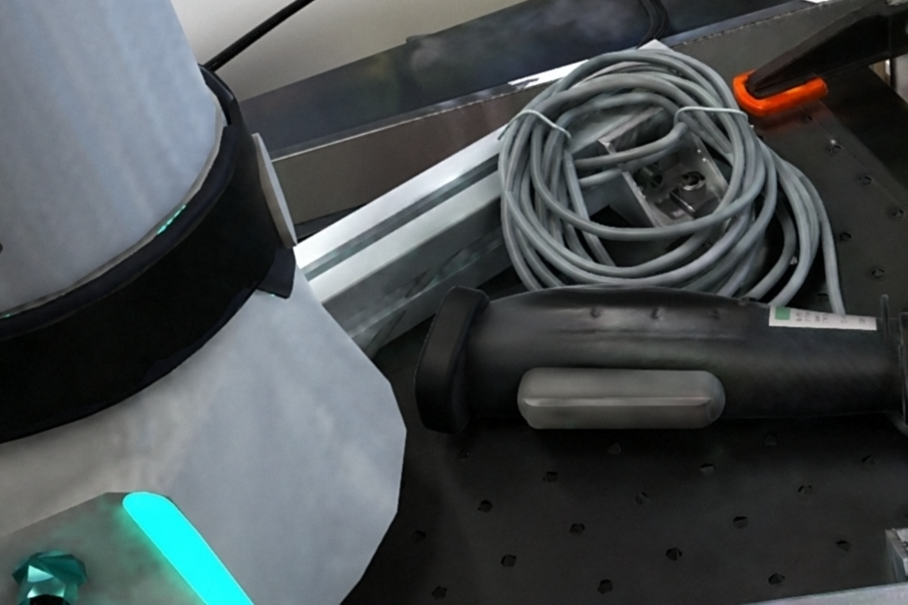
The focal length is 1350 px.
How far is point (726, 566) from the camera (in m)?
0.443
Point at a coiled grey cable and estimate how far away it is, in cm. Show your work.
Pixel: (547, 177)
Edges: (498, 164), (801, 182)
Apparent span = √((801 - 498)² + (182 - 164)²) = 304 px
Real span ≈ 12.6 cm
Depth = focal length × real span / apparent span = 1350 × 12.6 / 304 = 56.0 cm
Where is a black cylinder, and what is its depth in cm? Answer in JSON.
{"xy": [850, 362], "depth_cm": 45.7}
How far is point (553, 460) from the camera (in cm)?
48.7
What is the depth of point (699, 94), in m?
0.573
